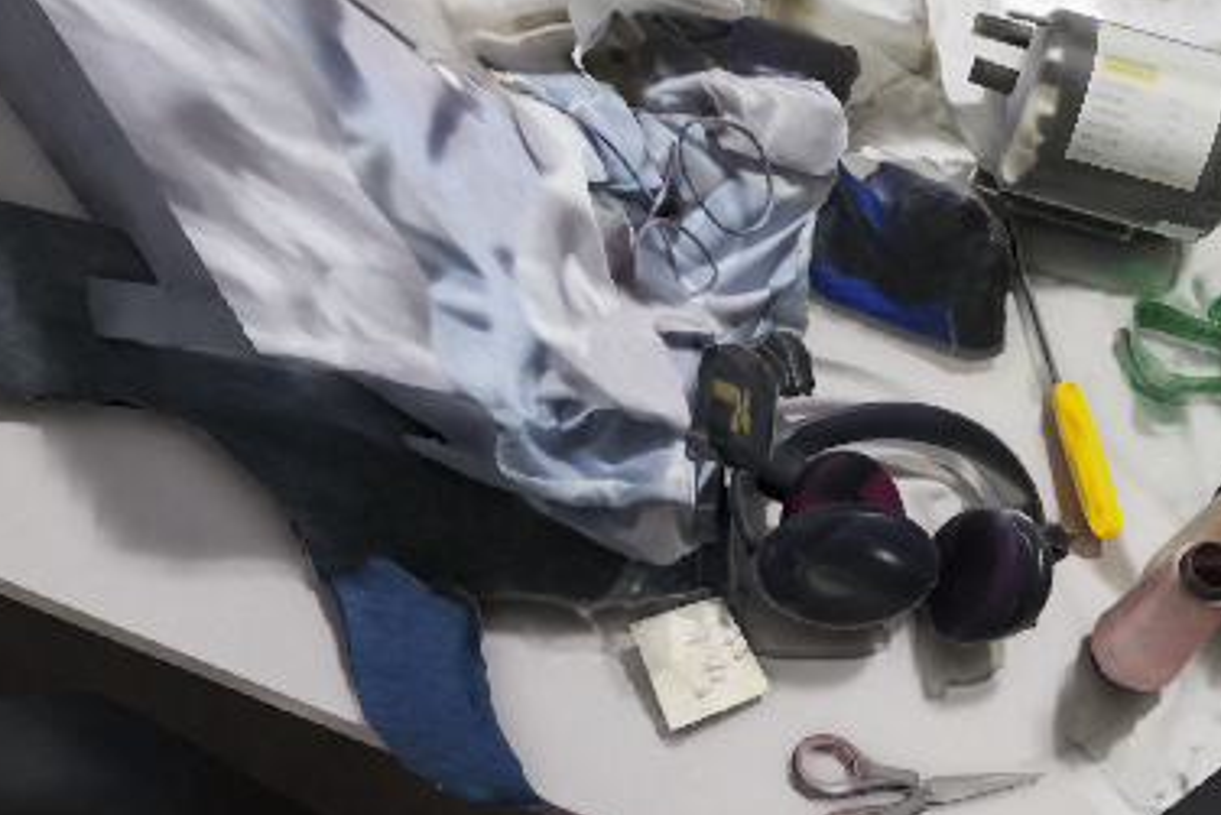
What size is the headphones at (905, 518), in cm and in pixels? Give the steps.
Real size ≈ 19.8 cm
Edge pixels: (727, 496), (1077, 541)
Apparent size = √((1077 − 727)² + (541 − 496)²) = 353 px
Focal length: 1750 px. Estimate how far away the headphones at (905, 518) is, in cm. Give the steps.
Depth = focal length × real size ÷ apparent size = 1750 × 19.8 ÷ 353 = 98.2 cm
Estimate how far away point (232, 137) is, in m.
0.926
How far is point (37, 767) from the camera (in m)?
1.088
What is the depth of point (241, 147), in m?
0.925
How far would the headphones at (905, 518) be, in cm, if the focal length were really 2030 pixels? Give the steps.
Depth = focal length × real size ÷ apparent size = 2030 × 19.8 ÷ 353 = 113.9 cm
